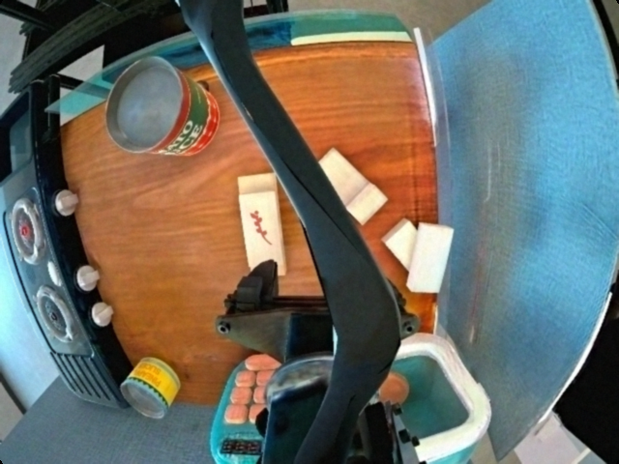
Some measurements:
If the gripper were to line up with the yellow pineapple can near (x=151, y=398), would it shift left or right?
Left.
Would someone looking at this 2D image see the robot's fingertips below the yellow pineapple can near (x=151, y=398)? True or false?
False.
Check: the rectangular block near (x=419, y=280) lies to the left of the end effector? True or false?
False.
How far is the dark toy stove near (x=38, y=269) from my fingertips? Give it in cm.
35.3cm.
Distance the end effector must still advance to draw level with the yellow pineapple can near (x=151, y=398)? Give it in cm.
1.2cm.
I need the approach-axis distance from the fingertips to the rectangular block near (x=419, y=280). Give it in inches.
1.2in.
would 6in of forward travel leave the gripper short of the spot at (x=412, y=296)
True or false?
False.
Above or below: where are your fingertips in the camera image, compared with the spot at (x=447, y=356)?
Above.
